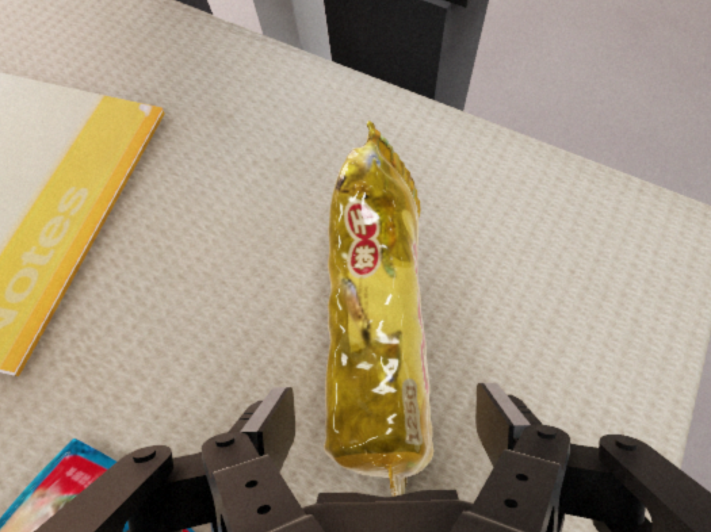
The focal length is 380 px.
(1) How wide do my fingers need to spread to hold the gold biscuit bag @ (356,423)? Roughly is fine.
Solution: 5 cm
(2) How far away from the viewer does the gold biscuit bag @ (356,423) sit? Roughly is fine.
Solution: 16 cm
